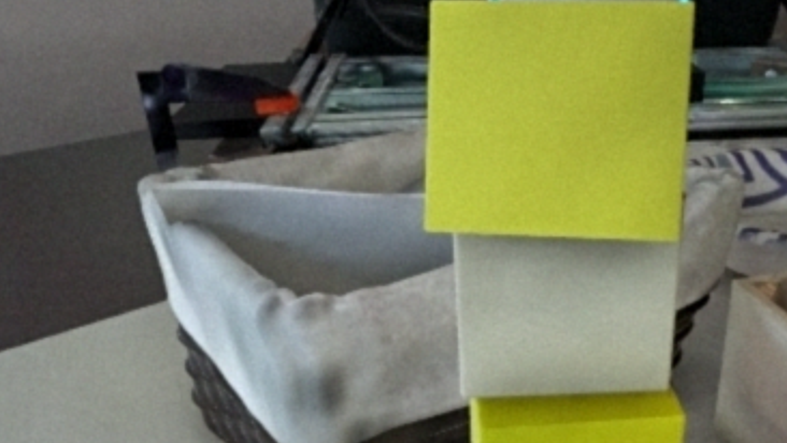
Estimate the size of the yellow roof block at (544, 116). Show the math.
True size: about 2.9 cm
Edges: (428, 113), (687, 121)
Apparent size = sqrt((687 - 428)^2 + (121 - 113)^2) = 259 px
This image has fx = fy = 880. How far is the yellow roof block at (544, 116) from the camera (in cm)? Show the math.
Distance from the camera = focal length * true size / apparent size = 880 * 2.9 / 259 = 9.9 cm
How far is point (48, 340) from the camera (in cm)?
39.9
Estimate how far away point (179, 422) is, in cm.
34.0
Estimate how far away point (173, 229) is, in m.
0.272
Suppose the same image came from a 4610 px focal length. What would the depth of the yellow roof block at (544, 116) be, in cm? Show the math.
Distance from the camera = focal length * true size / apparent size = 4610 * 2.9 / 259 = 51.6 cm
